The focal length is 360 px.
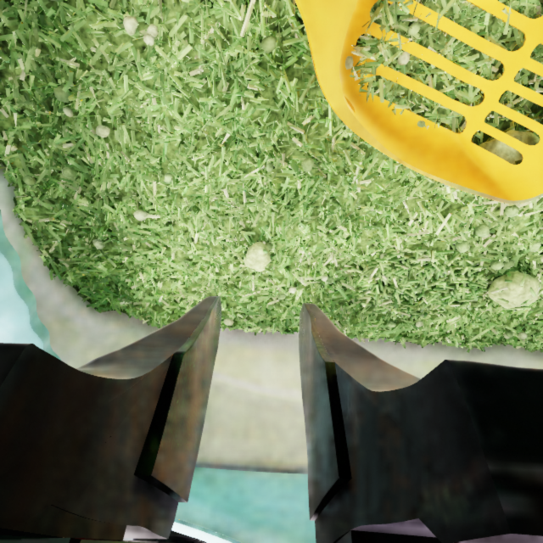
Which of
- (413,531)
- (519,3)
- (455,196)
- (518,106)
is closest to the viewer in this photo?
(413,531)

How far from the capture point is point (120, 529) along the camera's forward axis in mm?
62

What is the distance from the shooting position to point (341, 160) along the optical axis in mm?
169

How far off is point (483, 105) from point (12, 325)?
195 mm

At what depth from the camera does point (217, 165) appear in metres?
0.169

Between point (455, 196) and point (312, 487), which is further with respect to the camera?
point (455, 196)

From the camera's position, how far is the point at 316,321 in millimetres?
116

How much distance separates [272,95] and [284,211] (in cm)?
5.5

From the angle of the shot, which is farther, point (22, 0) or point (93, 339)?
point (93, 339)

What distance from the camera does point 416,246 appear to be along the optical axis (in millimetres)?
201

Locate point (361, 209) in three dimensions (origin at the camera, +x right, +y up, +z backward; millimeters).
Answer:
(45, 31, -184)

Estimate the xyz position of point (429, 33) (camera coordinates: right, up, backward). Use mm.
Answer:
(60, 91, -139)

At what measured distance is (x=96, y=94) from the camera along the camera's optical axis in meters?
0.153

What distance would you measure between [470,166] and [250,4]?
110 mm

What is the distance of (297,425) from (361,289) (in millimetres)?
88

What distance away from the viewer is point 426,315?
0.741ft

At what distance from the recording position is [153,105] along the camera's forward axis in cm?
15.6
